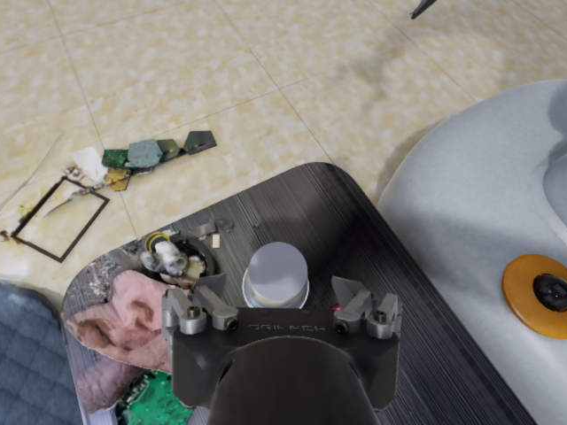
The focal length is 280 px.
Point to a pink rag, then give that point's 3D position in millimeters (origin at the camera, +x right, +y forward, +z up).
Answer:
[130, 327], at (-150, 269, -112)

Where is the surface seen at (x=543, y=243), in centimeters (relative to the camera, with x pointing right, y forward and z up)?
(32.7, 35.4, -4.0)

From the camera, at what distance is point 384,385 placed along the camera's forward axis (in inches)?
4.15

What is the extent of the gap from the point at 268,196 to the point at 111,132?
0.584 metres

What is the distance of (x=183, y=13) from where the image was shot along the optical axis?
3.047 feet

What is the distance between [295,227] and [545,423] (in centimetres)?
38.5

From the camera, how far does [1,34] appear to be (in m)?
0.847

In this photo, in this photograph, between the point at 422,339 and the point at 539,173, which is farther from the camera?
the point at 539,173

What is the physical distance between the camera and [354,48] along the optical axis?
0.901 m

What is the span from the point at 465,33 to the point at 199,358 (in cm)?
127.0

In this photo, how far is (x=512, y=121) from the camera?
1.436 ft

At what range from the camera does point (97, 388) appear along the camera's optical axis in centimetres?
27.2

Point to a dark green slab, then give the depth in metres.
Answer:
(108,160), 0.676 metres

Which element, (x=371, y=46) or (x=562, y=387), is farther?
(x=371, y=46)

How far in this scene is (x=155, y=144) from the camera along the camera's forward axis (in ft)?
2.298

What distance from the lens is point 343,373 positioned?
0.077 metres

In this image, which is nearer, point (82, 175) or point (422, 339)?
point (422, 339)

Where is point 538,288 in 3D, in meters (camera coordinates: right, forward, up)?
(0.293, 0.324, -0.087)

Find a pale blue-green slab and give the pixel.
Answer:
(144, 153)

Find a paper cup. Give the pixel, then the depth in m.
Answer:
(281, 267), 0.256 m

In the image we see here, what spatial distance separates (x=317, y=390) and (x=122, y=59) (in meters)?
1.039
